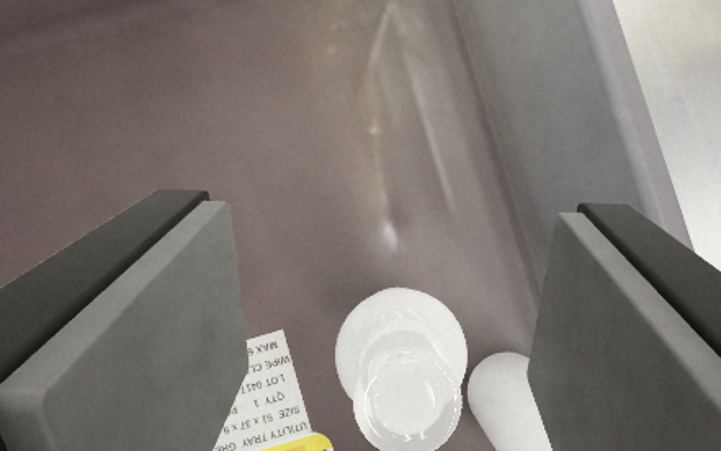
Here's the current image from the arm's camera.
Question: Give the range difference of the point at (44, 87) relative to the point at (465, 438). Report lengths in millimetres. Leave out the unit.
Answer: 37

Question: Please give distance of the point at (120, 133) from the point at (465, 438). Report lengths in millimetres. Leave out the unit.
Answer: 232

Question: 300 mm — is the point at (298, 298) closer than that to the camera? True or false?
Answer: True

